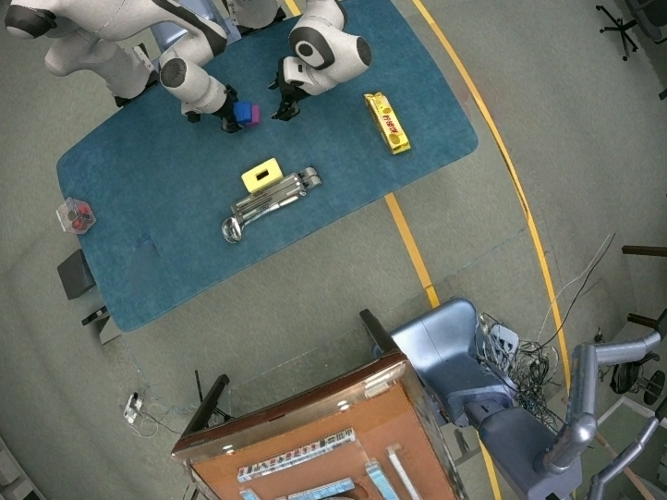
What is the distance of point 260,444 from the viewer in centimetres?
96.6

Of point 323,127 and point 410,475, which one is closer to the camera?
point 323,127

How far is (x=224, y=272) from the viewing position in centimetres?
94.1

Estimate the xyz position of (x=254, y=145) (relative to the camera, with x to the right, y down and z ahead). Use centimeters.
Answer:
(-24.1, -32.0, 93.2)

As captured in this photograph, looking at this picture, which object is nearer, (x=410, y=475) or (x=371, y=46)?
(x=371, y=46)

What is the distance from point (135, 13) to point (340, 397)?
1144 mm

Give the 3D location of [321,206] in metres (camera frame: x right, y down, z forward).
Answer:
(-0.034, -0.129, 0.954)

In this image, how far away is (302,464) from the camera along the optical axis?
980 millimetres

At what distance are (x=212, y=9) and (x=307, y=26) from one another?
666mm

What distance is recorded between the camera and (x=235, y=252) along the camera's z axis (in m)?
0.941

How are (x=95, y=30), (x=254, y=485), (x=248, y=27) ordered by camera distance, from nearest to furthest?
(x=95, y=30) → (x=248, y=27) → (x=254, y=485)

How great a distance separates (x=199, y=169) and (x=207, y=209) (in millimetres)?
130

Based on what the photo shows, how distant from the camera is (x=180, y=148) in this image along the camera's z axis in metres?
0.914

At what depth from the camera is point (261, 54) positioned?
36.16 inches

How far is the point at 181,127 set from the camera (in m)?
0.911

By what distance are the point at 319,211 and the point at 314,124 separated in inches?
10.72

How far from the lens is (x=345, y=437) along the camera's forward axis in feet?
3.102
